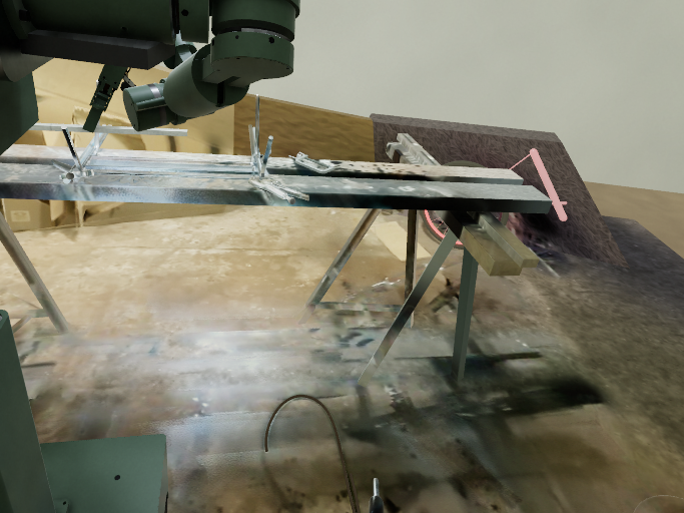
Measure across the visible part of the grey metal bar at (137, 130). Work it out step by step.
True size ≈ 20.0 cm
Opposite edges: (95, 129), (187, 132)
Apparent size = √((187 - 95)² + (132 - 129)²) = 92 px
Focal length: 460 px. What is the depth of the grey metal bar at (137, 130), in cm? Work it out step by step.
Depth = focal length · true size / apparent size = 460 · 20.0 / 92 = 100.0 cm
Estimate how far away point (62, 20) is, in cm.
42.7
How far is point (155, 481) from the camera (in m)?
1.021
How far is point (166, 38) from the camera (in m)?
0.458
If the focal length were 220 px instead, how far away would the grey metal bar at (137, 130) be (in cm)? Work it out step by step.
Depth = focal length · true size / apparent size = 220 · 20.0 / 92 = 47.8 cm
